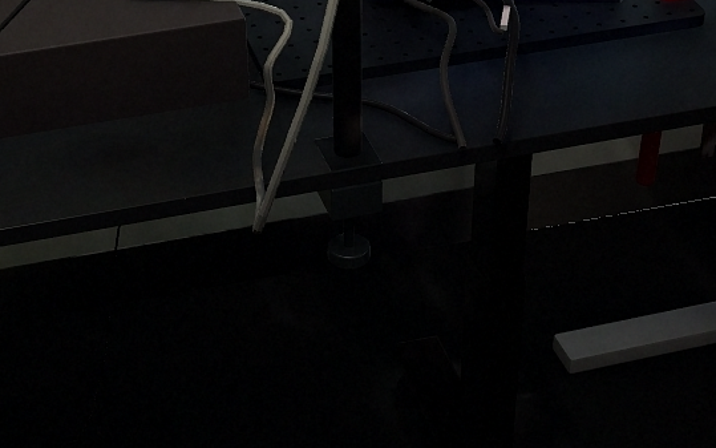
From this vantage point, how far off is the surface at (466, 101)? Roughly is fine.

About 1.4 m.

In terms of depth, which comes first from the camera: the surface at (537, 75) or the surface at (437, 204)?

The surface at (537, 75).

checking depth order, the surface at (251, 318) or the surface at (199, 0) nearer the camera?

The surface at (199, 0).

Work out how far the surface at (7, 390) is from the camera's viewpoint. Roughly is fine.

About 2.4 m.

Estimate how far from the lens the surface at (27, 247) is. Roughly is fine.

About 2.4 m.

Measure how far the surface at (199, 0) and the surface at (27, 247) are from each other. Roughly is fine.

About 1.1 m.

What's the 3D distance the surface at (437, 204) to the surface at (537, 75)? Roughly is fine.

About 1.2 m.

